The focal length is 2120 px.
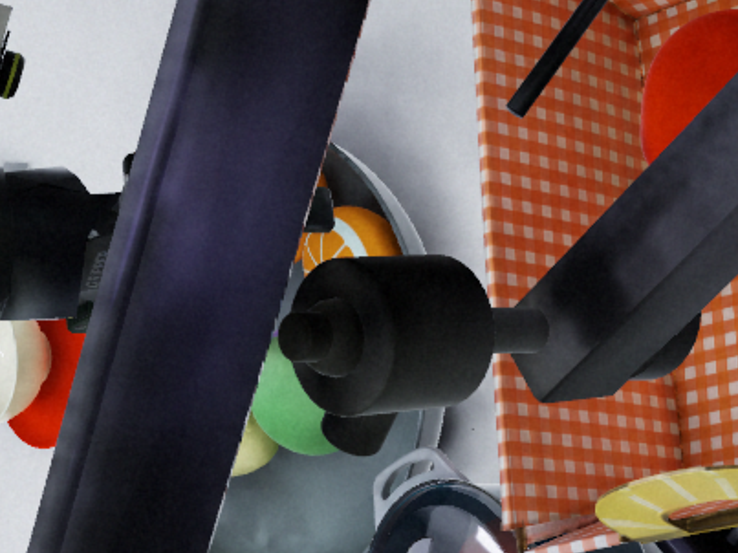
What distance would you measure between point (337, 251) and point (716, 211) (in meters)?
0.617

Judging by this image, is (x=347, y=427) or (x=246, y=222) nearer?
(x=246, y=222)

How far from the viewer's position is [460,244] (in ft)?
3.418

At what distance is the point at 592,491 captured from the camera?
0.835 metres

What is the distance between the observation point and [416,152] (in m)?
1.064

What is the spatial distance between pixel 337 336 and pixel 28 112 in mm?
912

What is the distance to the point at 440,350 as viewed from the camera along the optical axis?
421mm

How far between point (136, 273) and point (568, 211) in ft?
1.630

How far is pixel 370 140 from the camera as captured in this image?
3.568 ft

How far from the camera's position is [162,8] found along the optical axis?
3.967 ft

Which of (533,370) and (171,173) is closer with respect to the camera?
(171,173)

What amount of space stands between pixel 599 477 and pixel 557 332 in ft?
1.281

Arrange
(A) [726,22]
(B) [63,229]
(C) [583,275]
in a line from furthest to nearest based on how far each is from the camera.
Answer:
(B) [63,229]
(A) [726,22]
(C) [583,275]

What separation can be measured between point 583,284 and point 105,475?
0.115 meters

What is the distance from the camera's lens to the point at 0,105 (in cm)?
131.9

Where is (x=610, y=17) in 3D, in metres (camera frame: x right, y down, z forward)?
(0.105, -0.112, 0.912)

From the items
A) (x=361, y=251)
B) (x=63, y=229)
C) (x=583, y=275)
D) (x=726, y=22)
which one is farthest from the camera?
(x=361, y=251)

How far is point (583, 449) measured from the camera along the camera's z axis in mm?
838

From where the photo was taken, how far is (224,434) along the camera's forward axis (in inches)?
15.70

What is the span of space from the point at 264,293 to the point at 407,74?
27.05 inches

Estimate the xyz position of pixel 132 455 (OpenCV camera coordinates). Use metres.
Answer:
(-0.044, 0.033, 0.397)

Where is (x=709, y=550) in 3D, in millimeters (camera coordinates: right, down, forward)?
(146, 118, 907)

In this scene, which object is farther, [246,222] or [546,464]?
[546,464]
